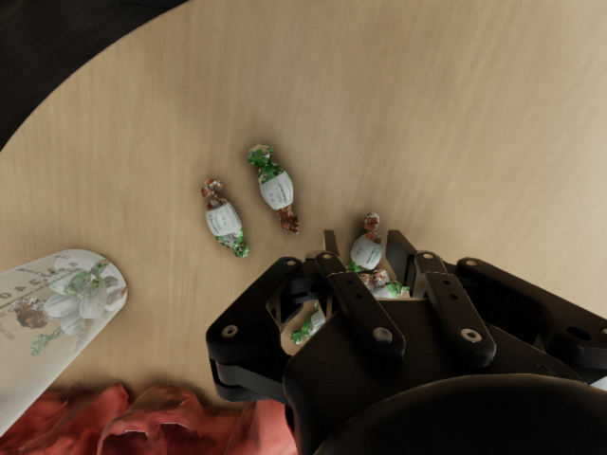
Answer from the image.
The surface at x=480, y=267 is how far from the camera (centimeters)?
Close to 11.5cm.
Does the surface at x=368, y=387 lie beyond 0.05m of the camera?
Yes.
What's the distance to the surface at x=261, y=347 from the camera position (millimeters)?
76mm, roughly.
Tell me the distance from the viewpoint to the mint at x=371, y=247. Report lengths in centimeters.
Somewhere near 17.0cm.
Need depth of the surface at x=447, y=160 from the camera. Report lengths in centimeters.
The surface at x=447, y=160 sits about 16.2cm away.
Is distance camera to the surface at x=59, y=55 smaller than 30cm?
No.
